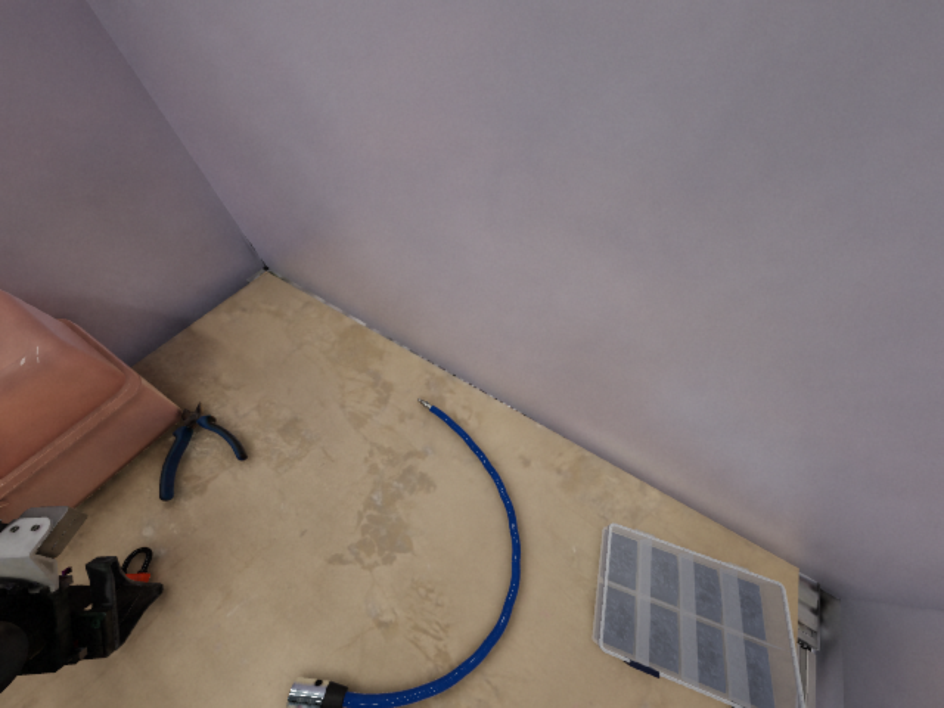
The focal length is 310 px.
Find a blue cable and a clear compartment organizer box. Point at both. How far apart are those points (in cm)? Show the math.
Blue cable: pixel (297, 698), depth ≈ 34.3 cm
Clear compartment organizer box: pixel (677, 620), depth ≈ 38.1 cm
Offset across the image ≈ 44.5 cm
Depth offset = 38.1 − 34.3 = 3.8 cm
Straight-line distance = √(offset across the image² + depth offset²) = √(44.5² + 3.8²) = 44.7 cm
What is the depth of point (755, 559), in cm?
44.9
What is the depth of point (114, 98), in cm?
44.8
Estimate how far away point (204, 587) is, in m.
0.412
